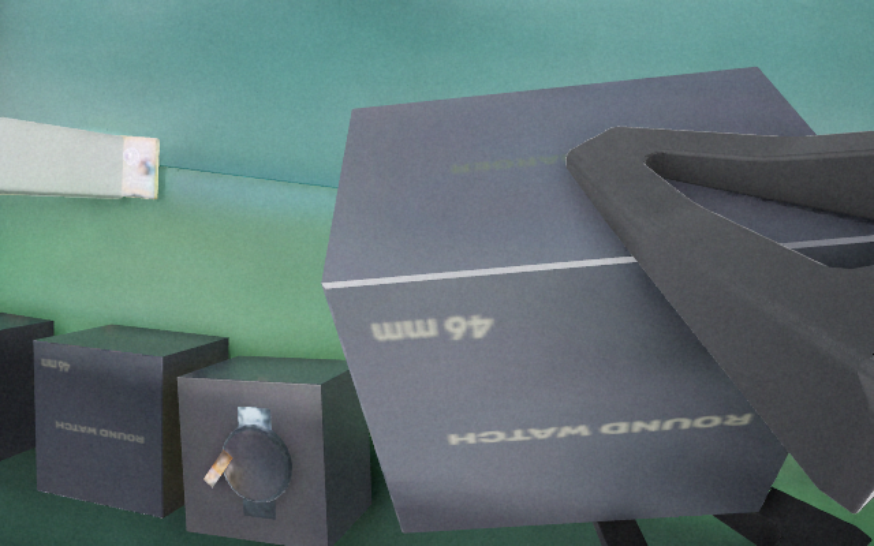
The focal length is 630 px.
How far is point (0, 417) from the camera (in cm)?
42.1
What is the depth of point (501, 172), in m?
0.125
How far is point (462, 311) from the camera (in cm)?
11.1
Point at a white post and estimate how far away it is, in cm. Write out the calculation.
Location: (129, 169)
Opposite edges: (77, 197), (80, 129)
Size in the image = sqrt((80 - 77)^2 + (197 - 129)^2) = 68 px
Physical size: about 4.1 cm
Distance = focal length * physical size / size in the image = 630 * 4.1 / 68 = 38.0 cm
